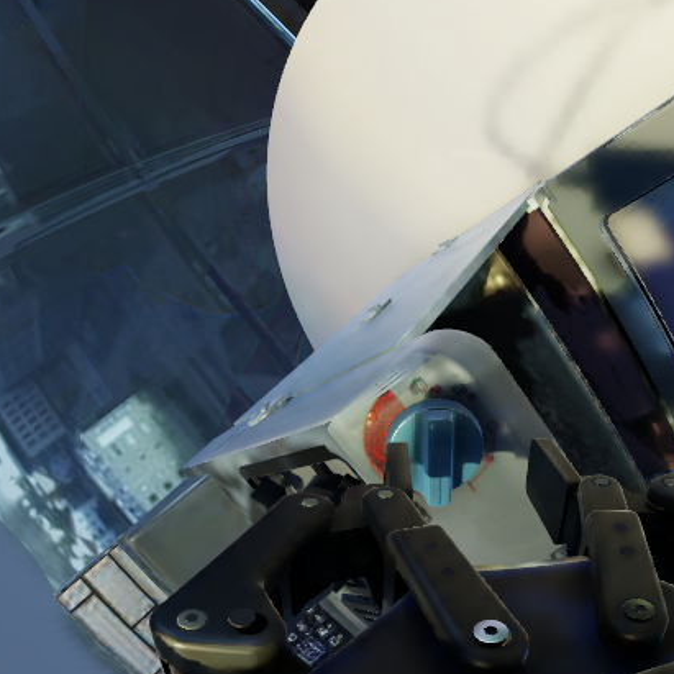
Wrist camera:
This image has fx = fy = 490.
To point right at the surface at (489, 323), the image-frame shift for the gripper is up.
Projected onto the approach axis, the distance from the fingertips to the surface at (489, 323) comes to 9.3 inches.
Horizontally, the surface at (537, 132) is offset from the gripper to the right.
The gap between the jaw tips and the surface at (450, 445) is about 0.5 inches.
